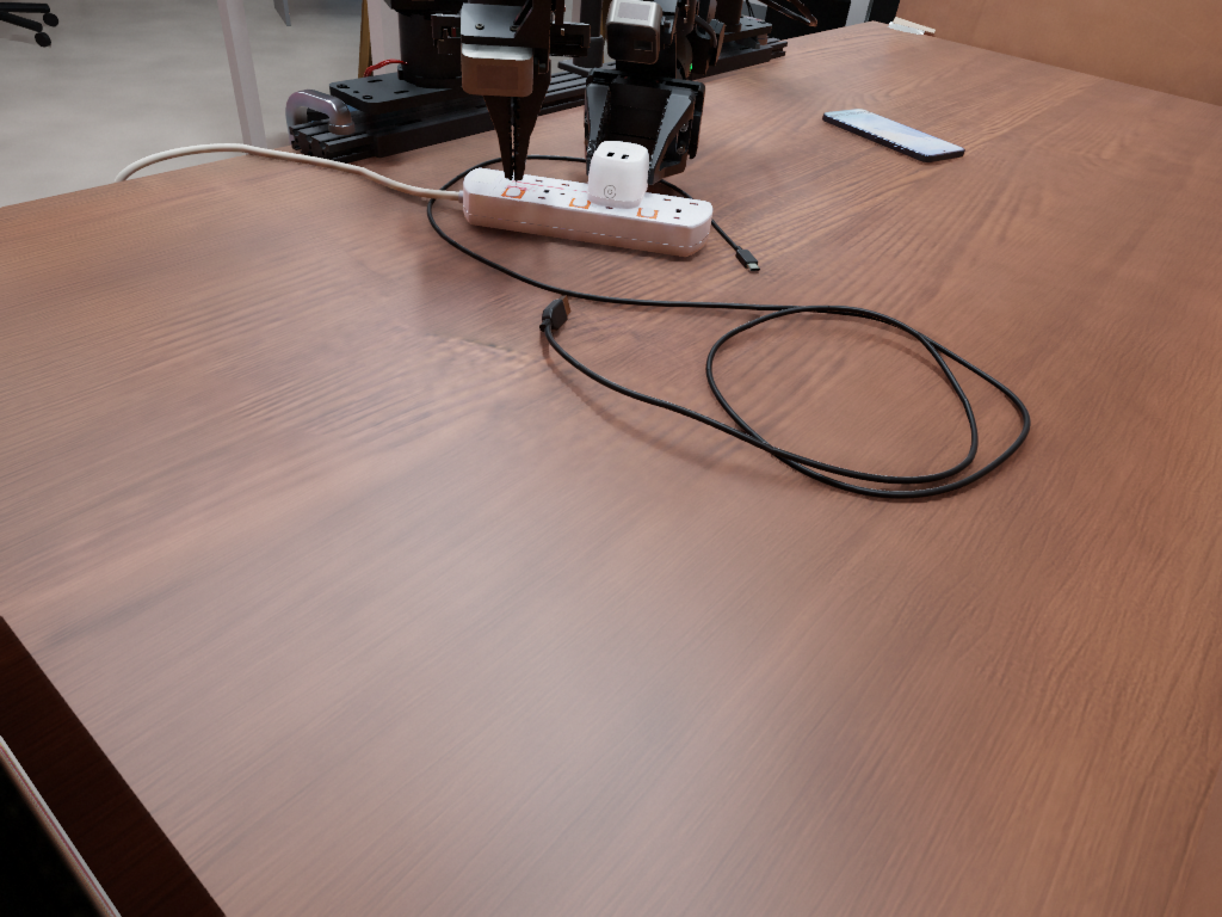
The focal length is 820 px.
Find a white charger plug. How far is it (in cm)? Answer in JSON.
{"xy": [624, 165], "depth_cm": 62.8}
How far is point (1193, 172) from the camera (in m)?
0.959
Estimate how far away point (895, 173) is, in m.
0.856
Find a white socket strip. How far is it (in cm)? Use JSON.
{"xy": [555, 208], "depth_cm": 63.4}
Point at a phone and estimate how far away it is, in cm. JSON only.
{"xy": [940, 151], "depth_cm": 90.2}
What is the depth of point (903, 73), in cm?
121.5
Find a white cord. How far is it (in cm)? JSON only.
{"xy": [306, 160], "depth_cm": 72.3}
